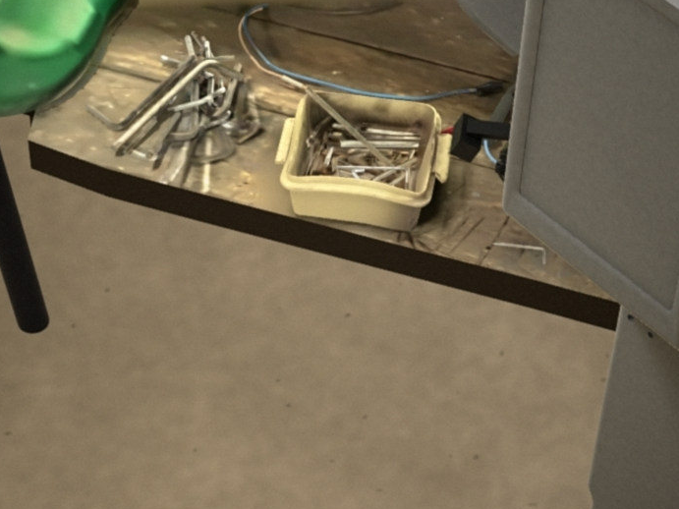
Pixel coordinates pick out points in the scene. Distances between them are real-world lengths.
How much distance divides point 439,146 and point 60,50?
44.8cm

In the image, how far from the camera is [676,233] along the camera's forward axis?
134.2 centimetres

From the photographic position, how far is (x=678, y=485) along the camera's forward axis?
179.2 cm

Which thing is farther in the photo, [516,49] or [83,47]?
[83,47]

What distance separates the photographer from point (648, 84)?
4.233 ft

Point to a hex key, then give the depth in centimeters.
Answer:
(117,144), 224.3 centimeters

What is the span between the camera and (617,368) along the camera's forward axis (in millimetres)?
1779

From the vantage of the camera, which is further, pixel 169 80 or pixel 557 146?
pixel 169 80

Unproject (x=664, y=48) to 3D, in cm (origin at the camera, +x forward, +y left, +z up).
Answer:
(126.1, -20.1, 12.7)

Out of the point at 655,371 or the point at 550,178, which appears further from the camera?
the point at 655,371

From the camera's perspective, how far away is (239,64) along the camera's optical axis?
2351 millimetres

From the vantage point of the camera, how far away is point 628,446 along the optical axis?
1.825 m

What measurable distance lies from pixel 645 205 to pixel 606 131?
5.6 cm

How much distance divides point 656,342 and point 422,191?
523 mm

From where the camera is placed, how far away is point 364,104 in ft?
7.413

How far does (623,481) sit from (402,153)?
55.1 cm

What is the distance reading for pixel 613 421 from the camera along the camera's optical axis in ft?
5.983

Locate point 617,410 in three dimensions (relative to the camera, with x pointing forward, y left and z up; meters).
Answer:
(1.810, -0.246, -0.138)
